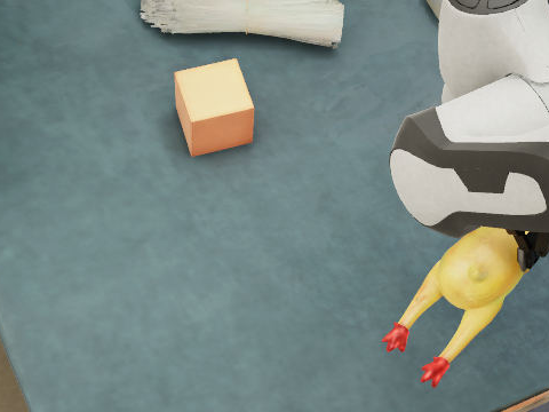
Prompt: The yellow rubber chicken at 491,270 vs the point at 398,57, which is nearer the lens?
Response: The yellow rubber chicken at 491,270.

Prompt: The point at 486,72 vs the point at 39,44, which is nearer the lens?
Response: The point at 486,72.

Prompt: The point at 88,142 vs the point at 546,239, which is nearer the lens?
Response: The point at 546,239.

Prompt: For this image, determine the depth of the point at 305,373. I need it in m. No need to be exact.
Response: 1.3 meters.

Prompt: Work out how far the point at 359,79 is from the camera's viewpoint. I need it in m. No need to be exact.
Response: 1.5 meters.

